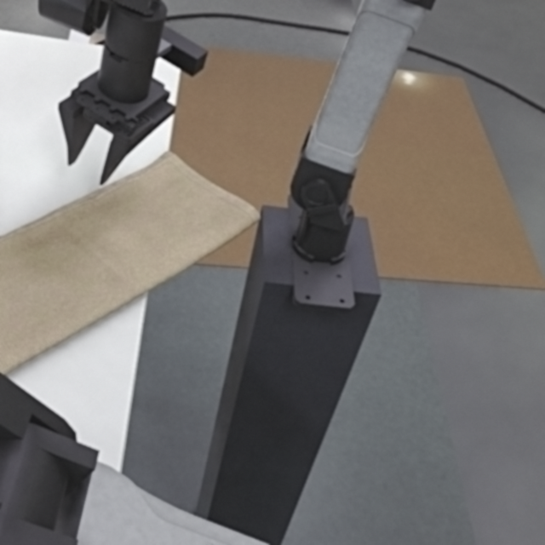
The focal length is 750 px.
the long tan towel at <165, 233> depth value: 34.3 inches
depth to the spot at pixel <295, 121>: 101.5 inches
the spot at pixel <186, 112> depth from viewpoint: 98.5 inches
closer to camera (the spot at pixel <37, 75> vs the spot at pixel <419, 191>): the spot at pixel <37, 75>
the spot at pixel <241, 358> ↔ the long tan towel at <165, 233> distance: 8.8 inches
